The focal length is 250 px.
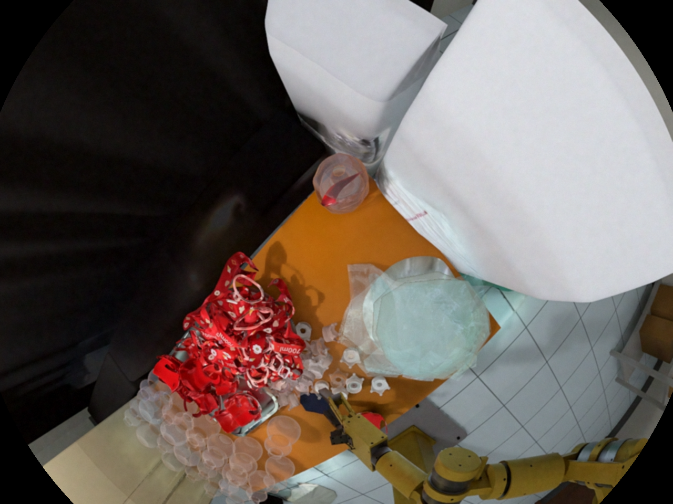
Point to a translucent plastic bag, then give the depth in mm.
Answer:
[448,323], 510 mm

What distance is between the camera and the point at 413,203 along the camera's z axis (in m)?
0.438

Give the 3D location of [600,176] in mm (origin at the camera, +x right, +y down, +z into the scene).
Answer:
(246, -71, 132)

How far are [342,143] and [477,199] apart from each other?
370 mm

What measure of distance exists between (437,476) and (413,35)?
1.771ft

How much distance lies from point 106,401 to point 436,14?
2.500 m

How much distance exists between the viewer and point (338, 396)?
475mm

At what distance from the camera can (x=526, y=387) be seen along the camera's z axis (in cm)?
86.6

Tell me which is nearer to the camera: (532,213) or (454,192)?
(532,213)

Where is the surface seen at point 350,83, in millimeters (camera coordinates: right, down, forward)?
(21, -240, 302)

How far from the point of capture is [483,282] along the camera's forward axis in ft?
2.786

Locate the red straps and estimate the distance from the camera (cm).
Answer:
(246,318), 49.0 cm

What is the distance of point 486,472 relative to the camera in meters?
0.214

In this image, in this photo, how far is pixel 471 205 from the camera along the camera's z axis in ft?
0.931

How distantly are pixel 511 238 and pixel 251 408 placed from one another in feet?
2.425

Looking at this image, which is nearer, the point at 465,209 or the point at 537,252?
the point at 537,252

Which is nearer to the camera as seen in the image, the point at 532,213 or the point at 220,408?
the point at 532,213

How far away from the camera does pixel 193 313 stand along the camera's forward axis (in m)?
0.502

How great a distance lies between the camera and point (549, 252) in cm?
21.7
